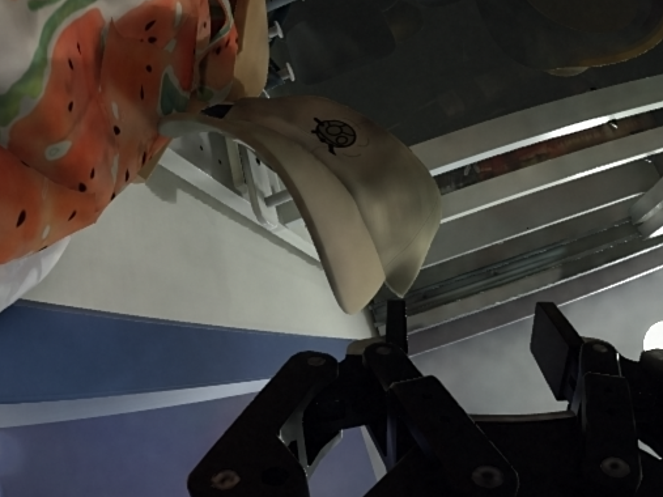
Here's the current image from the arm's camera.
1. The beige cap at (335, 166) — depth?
Looks like 9.4 in.
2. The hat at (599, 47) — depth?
Looks like 18.4 in.
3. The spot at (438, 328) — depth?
Looks like 40.7 in.
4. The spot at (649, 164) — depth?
Looks like 32.4 in.
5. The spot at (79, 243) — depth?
Looks like 9.8 in.
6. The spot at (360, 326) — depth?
Looks like 36.8 in.
